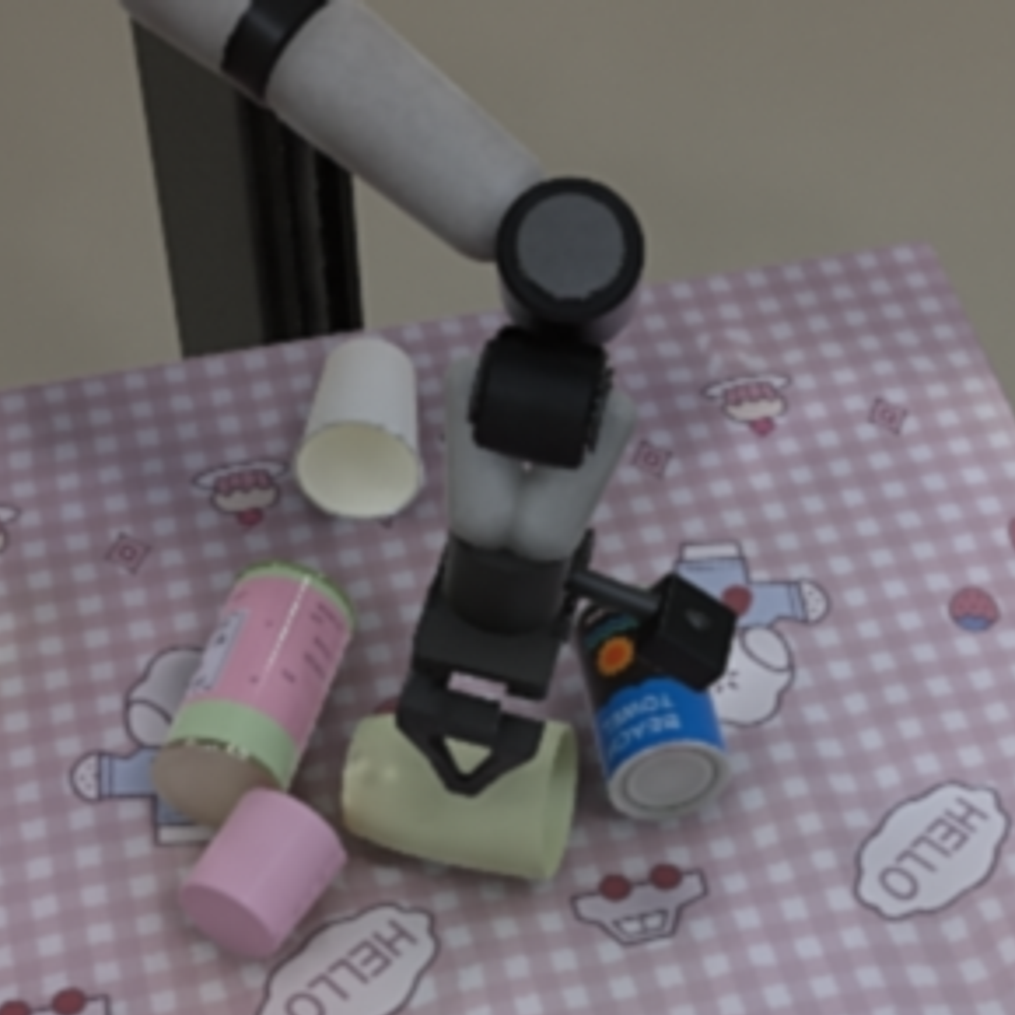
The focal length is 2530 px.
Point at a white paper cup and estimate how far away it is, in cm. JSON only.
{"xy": [358, 470], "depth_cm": 148.9}
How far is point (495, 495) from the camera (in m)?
1.116
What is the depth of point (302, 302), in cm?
190.4
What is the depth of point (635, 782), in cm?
130.9
